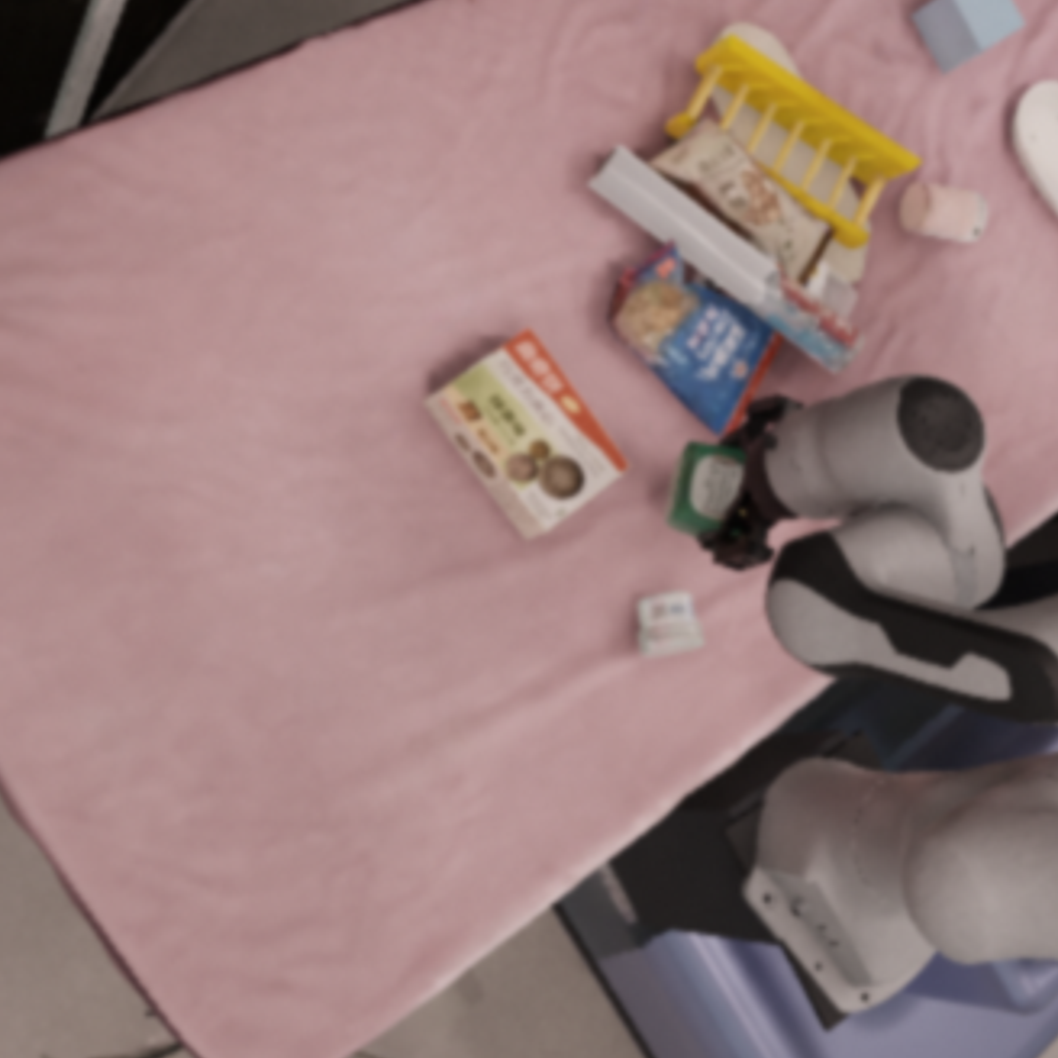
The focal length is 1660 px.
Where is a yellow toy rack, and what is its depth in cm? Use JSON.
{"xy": [737, 69], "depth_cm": 154.6}
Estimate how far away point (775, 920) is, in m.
1.450
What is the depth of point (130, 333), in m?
1.290
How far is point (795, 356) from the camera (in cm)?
158.6
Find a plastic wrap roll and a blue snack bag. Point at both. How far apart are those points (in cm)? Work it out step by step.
Plastic wrap roll: pixel (711, 237), depth ~ 150.2 cm
Blue snack bag: pixel (678, 343), depth ~ 149.1 cm
Gap across the image ~ 10.1 cm
Depth gap = 150.2 - 149.1 = 1.1 cm
Distance = sqrt(gap across the image**2 + depth gap**2) = sqrt(10.1**2 + 1.1**2) = 10.2 cm
